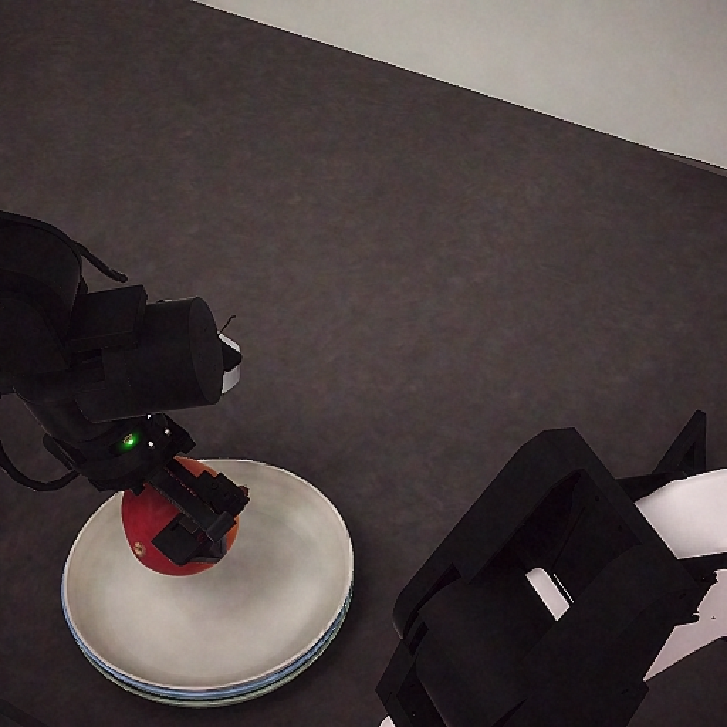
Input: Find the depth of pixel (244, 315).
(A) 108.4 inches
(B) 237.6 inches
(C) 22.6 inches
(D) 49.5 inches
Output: (D) 49.5 inches
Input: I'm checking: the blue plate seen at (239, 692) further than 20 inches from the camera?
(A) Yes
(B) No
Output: (A) Yes
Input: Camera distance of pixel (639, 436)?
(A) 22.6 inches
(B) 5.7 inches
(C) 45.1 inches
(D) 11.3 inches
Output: (C) 45.1 inches
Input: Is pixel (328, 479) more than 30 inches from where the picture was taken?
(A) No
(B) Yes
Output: (B) Yes
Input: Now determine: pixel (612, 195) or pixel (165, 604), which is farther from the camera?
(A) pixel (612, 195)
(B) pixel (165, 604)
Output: (A) pixel (612, 195)
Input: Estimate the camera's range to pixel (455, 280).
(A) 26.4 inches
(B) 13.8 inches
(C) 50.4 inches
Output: (C) 50.4 inches
